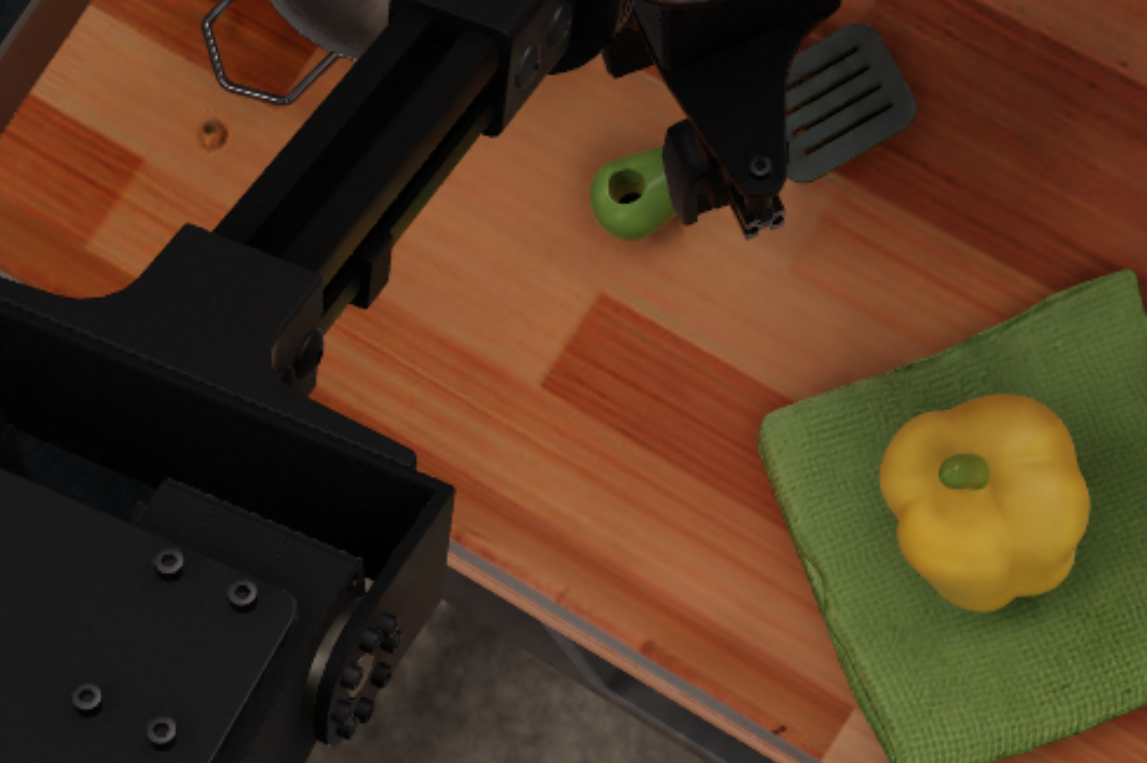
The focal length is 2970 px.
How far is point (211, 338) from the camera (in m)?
0.47
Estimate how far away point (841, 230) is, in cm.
79.8
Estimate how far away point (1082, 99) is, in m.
0.79
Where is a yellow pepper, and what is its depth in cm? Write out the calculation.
Location: (1021, 506)
Edge pixels: (896, 532), (1078, 472)
Span in pixels = sqrt((1078 - 896)**2 + (532 - 472)**2) = 192 px
True span ~ 4.5 cm
Distance from the camera = focal length * true span / span in pixels = 2970 * 4.5 / 192 = 69.6 cm
